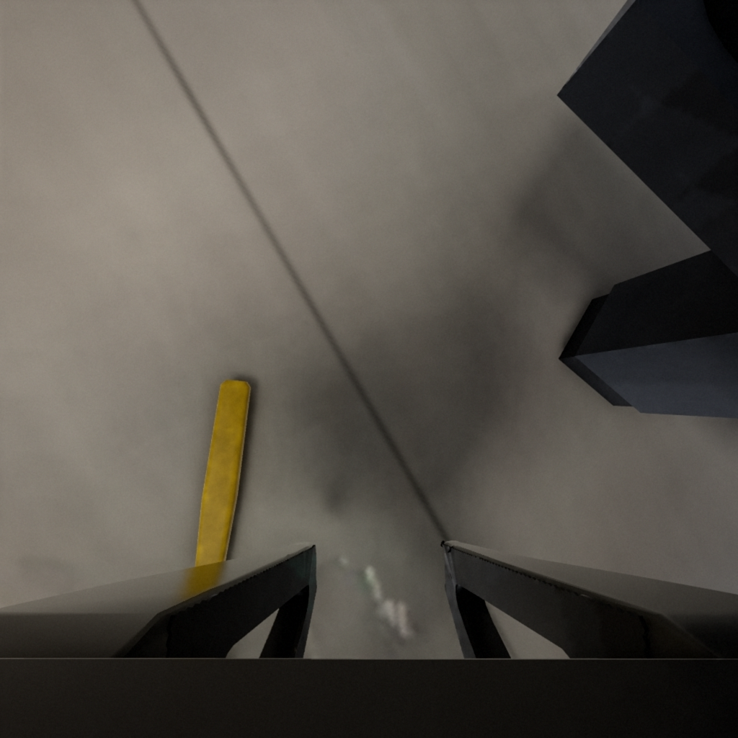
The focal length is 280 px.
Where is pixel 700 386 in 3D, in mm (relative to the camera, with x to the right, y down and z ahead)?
(120, 6, 103)

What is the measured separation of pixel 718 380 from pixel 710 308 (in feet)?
0.083

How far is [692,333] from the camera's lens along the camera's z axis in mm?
91

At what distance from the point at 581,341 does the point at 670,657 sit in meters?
0.139

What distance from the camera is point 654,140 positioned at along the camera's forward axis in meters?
0.046

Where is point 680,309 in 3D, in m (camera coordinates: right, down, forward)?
(0.110, -0.021, 0.100)

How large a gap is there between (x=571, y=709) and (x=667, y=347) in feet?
0.410

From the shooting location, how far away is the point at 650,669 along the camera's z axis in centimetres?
1.9

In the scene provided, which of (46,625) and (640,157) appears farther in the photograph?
(640,157)

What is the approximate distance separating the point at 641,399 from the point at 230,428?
0.569 feet

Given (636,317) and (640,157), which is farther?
(636,317)

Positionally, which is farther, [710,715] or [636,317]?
[636,317]

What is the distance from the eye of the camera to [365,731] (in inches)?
0.60

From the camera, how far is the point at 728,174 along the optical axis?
4.4cm

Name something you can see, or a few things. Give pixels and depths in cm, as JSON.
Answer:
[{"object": "yellow handled wire brush", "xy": [227, 474], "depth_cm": 10.0}]

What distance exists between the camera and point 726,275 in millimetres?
94

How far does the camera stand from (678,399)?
11.4cm

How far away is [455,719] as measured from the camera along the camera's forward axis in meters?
0.016
